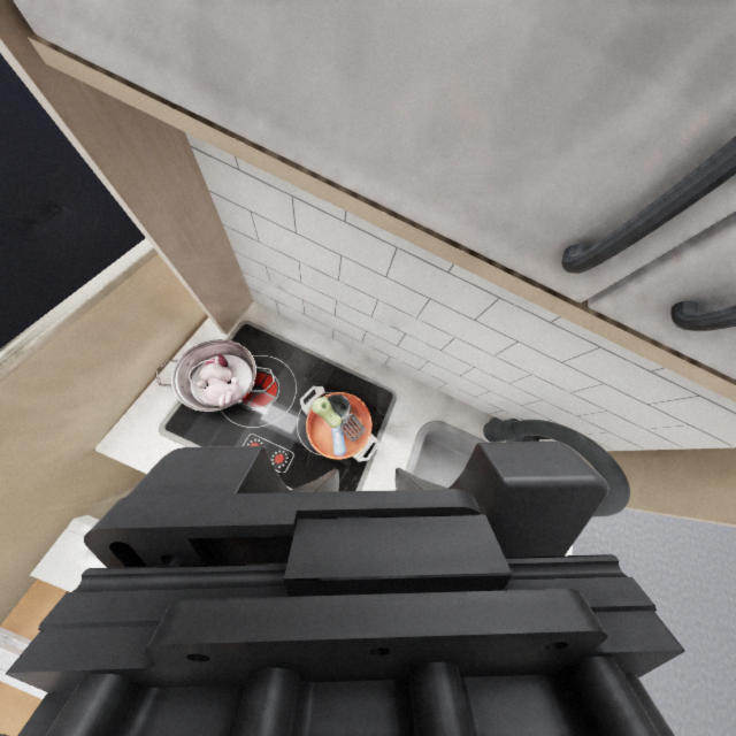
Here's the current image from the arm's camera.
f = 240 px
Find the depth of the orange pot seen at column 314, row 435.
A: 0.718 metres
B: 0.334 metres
B: 0.334 metres

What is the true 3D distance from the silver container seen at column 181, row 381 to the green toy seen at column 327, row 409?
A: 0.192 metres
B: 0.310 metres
A: 0.192 metres

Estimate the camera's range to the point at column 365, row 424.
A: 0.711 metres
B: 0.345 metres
B: 0.345 metres

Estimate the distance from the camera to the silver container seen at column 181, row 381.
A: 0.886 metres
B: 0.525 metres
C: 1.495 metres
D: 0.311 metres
D: 0.311 metres

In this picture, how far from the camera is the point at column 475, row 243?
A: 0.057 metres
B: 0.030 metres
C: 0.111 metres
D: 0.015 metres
C: 0.111 metres

